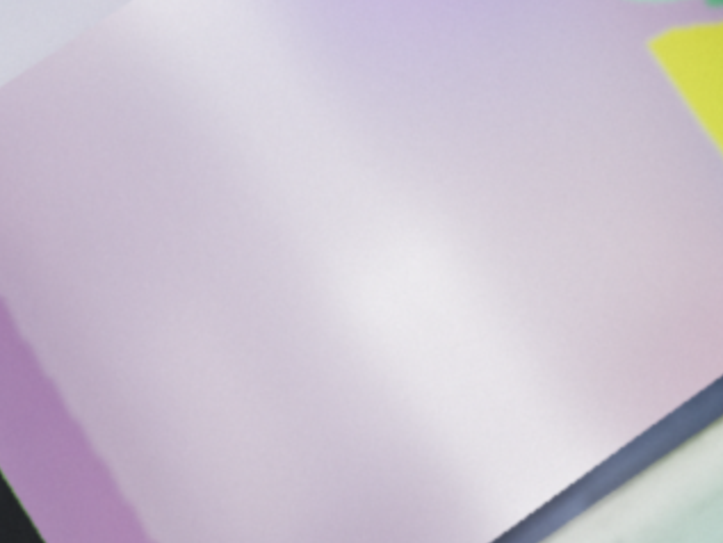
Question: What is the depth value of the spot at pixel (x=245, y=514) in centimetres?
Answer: about 28.4 cm

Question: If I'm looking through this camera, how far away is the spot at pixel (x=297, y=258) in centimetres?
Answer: about 30.3 cm

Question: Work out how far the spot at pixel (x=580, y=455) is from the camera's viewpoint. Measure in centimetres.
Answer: about 27.6 cm

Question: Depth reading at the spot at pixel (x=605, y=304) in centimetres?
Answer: about 28.7 cm

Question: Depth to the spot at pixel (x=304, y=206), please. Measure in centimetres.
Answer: about 30.7 cm

